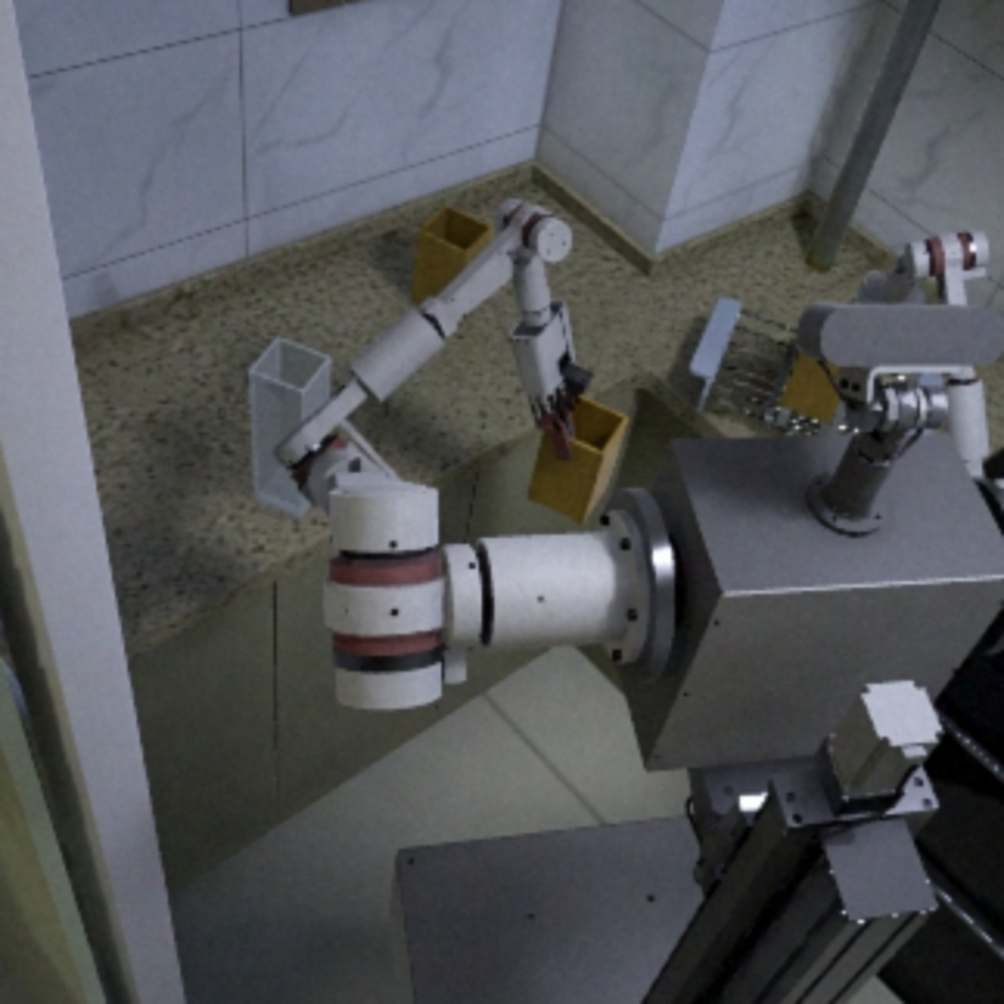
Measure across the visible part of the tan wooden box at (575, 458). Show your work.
True span: about 15.7 cm
Endpoints: (552, 509), (600, 404)
Span in pixels = sqrt((600 - 552)^2 + (509 - 404)^2) = 115 px
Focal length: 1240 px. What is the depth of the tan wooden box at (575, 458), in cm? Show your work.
Depth = focal length * true span / span in pixels = 1240 * 15.7 / 115 = 169.3 cm
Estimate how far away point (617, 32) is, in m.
1.96
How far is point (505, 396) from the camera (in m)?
1.89
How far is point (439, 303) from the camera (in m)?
1.34
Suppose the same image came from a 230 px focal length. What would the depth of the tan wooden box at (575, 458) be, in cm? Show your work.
Depth = focal length * true span / span in pixels = 230 * 15.7 / 115 = 31.4 cm
